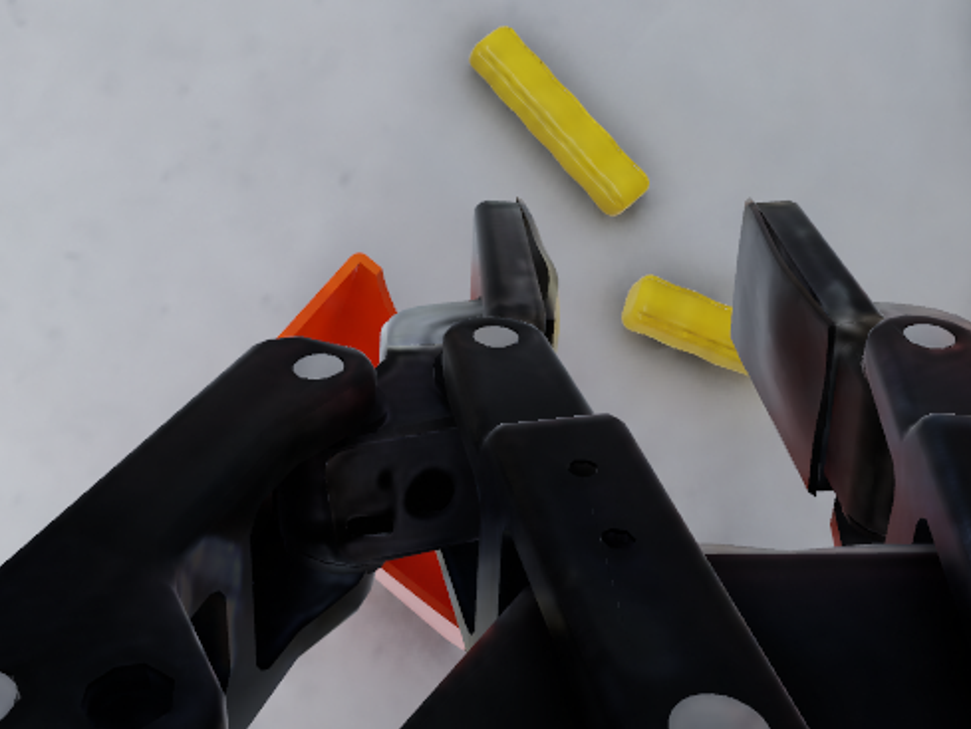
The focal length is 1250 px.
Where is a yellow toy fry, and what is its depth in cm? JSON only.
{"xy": [568, 136], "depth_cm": 29.4}
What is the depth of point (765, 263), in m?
0.156
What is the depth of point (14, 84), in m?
0.286
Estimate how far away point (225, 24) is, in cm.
30.0
